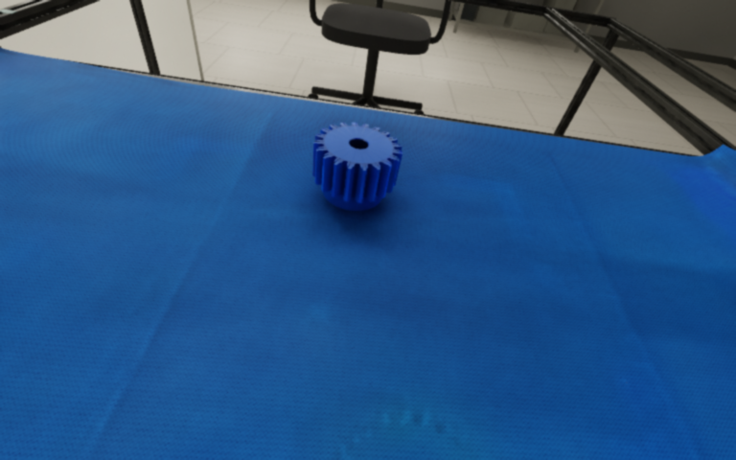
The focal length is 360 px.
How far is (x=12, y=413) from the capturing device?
157 mm

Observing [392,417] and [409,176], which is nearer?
[392,417]

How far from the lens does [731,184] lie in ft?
1.28

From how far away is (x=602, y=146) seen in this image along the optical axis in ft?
1.39

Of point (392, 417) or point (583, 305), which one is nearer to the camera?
point (392, 417)

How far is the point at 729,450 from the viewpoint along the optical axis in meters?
0.19

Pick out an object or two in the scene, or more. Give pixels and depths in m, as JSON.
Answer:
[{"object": "blue gear", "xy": [358, 162], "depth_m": 0.249}]

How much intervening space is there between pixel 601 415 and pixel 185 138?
1.189 ft

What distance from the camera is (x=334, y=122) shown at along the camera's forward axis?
380 mm

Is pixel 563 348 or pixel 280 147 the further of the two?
pixel 280 147

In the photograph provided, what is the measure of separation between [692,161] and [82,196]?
0.61 metres

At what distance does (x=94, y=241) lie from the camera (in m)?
0.23

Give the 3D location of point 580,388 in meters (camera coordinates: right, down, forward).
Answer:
(0.118, 0.088, 0.201)

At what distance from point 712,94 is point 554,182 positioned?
1.695 ft

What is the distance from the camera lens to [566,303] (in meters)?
0.24

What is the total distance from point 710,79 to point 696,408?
687 millimetres

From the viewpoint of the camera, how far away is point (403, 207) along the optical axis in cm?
29.4

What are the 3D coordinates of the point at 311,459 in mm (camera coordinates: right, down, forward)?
(-25, 101, 160)
